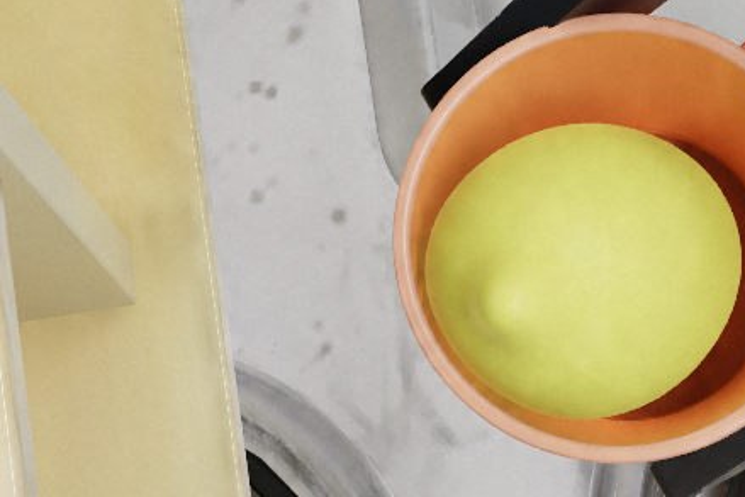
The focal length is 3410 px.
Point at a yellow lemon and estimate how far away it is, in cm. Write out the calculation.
Location: (588, 243)
Edges: (476, 376), (693, 159)
Apparent size = √((693 - 476)² + (376 - 159)²) = 307 px
Real size ≈ 4.0 cm
Distance from the camera = focal length × real size / apparent size = 3410 × 4.0 / 307 = 44.4 cm
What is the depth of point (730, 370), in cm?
47.0
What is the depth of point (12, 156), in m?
0.375
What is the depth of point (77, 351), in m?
0.464
